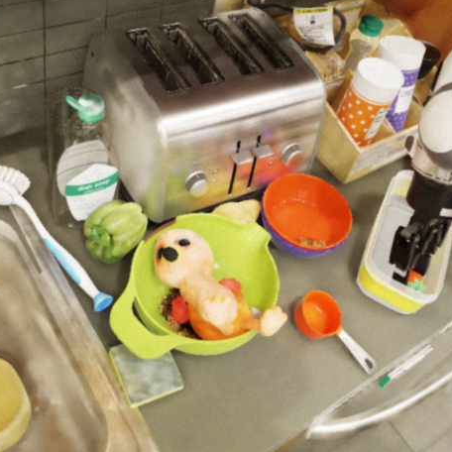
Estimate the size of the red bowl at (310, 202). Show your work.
Physical size ~ 14.1 cm
Edges: (265, 191), (348, 233)
Size in pixels = sqrt((348 - 265)**2 + (233 - 191)**2) = 93 px
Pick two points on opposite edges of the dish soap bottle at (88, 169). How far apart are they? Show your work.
Physical size ~ 8.7 cm
Edges: (54, 169), (119, 169)
Size in pixels = 119 - 54 = 65 px
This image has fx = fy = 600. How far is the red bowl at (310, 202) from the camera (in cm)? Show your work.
Depth = focal length * physical size / size in pixels = 600 * 14.1 / 93 = 91.0 cm
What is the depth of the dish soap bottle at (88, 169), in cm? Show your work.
Depth = focal length * physical size / size in pixels = 600 * 8.7 / 65 = 80.3 cm
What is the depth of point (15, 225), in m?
0.849
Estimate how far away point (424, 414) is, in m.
1.707
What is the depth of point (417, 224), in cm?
82.1
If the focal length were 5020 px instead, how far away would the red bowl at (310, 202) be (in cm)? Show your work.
Depth = focal length * physical size / size in pixels = 5020 * 14.1 / 93 = 761.1 cm
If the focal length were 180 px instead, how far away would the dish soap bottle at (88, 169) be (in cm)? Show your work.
Depth = focal length * physical size / size in pixels = 180 * 8.7 / 65 = 24.1 cm
